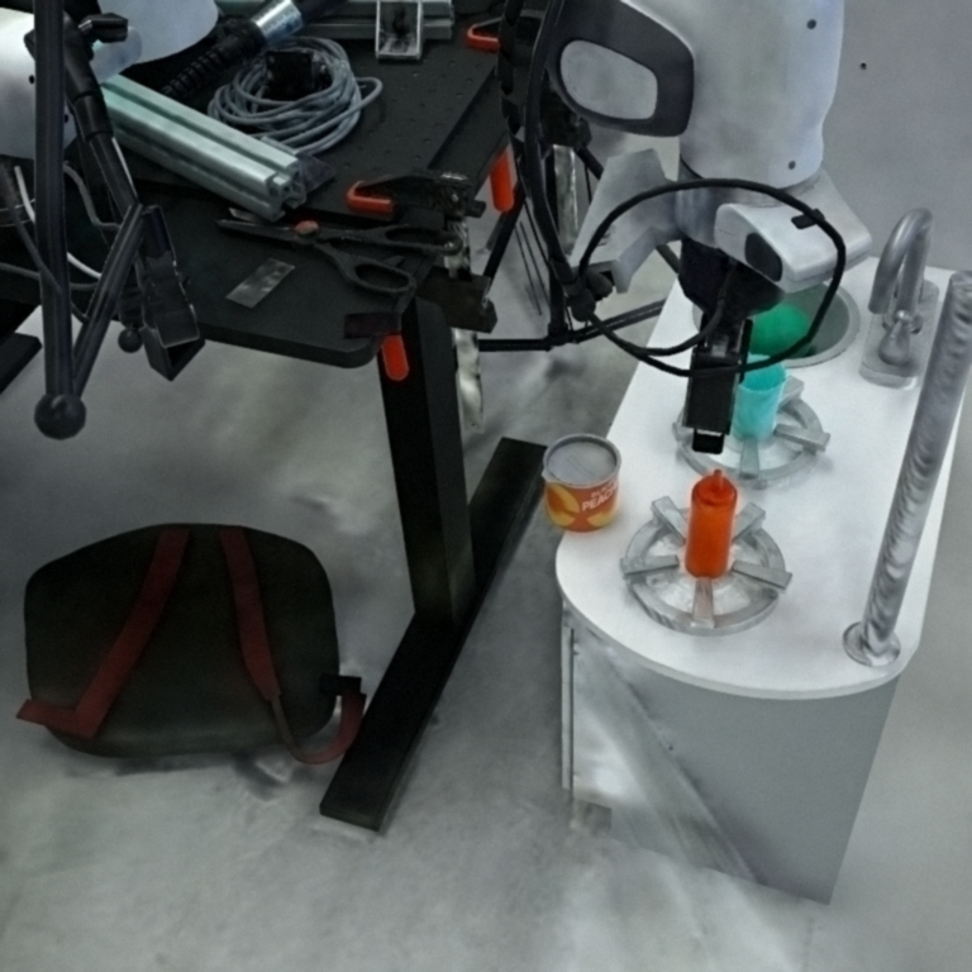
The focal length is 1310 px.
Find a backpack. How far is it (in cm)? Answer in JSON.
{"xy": [180, 604], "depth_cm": 157.4}
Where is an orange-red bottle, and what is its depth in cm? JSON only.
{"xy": [705, 544], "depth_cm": 103.7}
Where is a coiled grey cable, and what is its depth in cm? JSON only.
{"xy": [303, 132], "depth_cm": 108.9}
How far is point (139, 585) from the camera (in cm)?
159.9
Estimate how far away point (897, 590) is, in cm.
96.1
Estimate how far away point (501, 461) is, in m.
1.775
